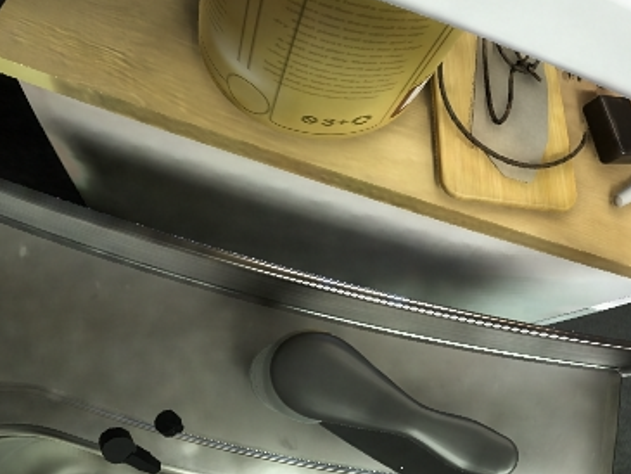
From the camera, how far is the black charger @ column 630, row 140 in centimetres?
Answer:
39.4
If I'm looking through this camera, how far away is the tap lever @ column 312, row 376 in centimetres?
Answer:
22.9
Depth of the point at column 223, row 403 from the viewer in centimetres?
Answer:
31.9
How far is the point at column 223, row 403 to the black charger @ column 630, row 140 in centimetres?
Answer:
36.6
Range to the point at column 566, row 355 in centimetres?
Answer:
34.7
